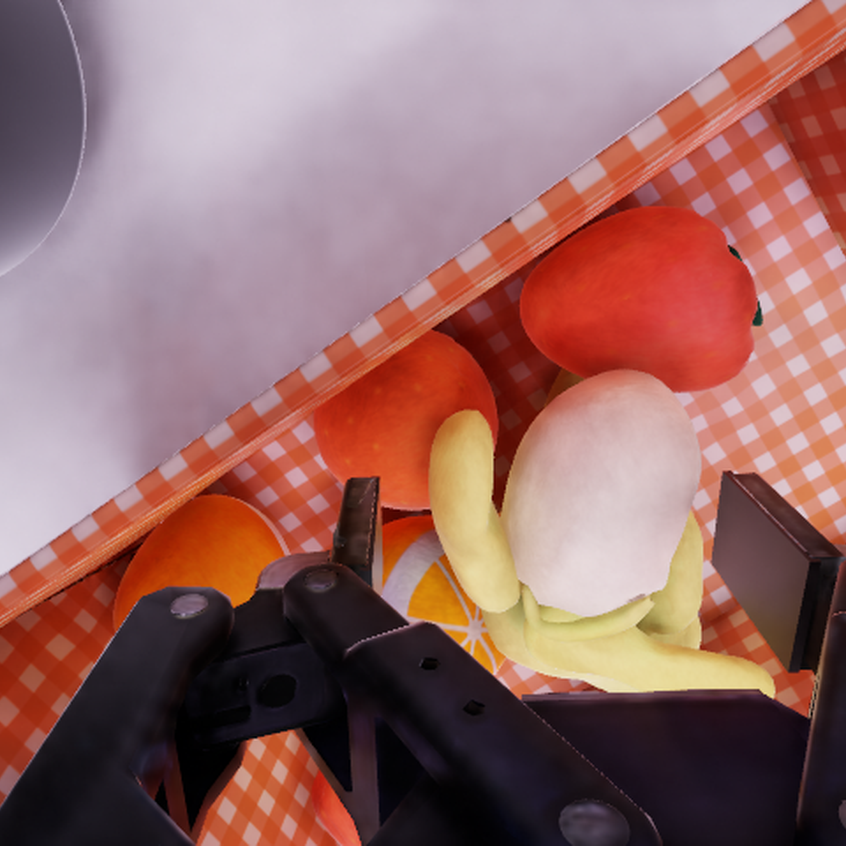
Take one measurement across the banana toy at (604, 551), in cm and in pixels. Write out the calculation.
True size ≈ 5.9 cm
Endpoints: (467, 595), (697, 523)
Size in pixels = sqrt((697 - 467)^2 + (595 - 523)^2) = 241 px
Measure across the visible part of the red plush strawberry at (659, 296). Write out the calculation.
True size ≈ 5.2 cm
Endpoints: (528, 276), (761, 313)
Size in pixels = sqrt((761 - 528)^2 + (313 - 276)^2) = 236 px
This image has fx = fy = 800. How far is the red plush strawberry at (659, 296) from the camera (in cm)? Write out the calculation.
Depth = focal length * true size / size in pixels = 800 * 5.2 / 236 = 17.6 cm
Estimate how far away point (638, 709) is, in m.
0.096
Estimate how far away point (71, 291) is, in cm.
22.8
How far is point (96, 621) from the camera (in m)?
0.210
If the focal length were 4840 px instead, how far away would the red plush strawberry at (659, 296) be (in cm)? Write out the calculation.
Depth = focal length * true size / size in pixels = 4840 * 5.2 / 236 = 106.6 cm
